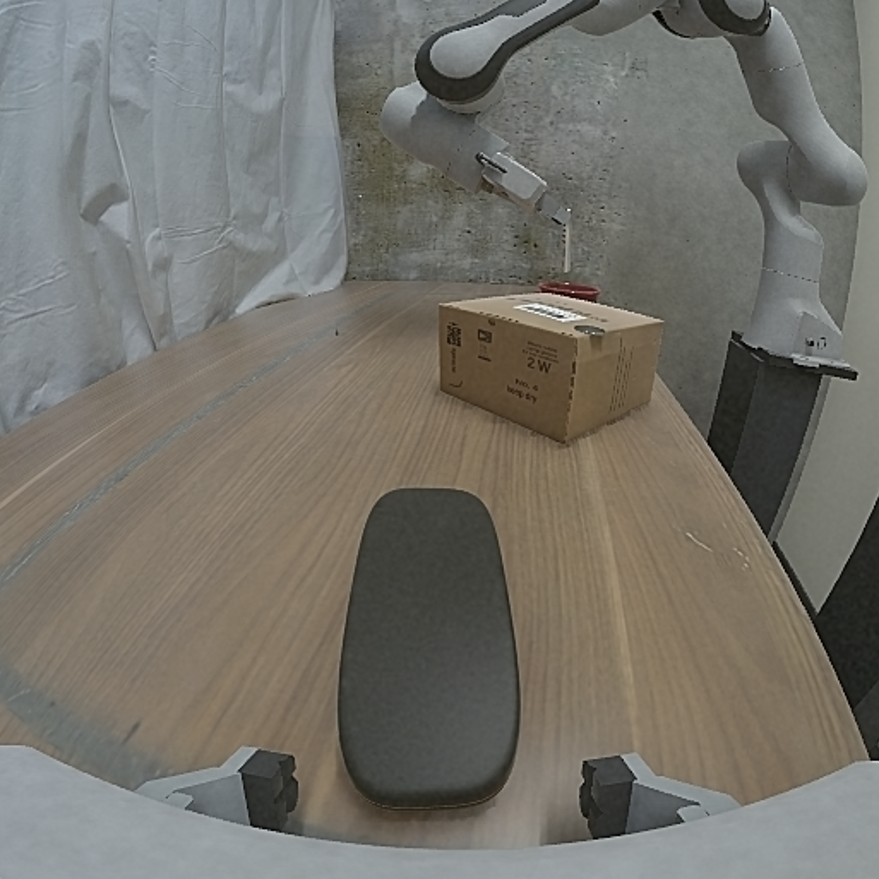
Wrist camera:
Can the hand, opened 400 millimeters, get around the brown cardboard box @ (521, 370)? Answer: Yes
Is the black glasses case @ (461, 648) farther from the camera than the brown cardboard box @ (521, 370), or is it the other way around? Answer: The brown cardboard box
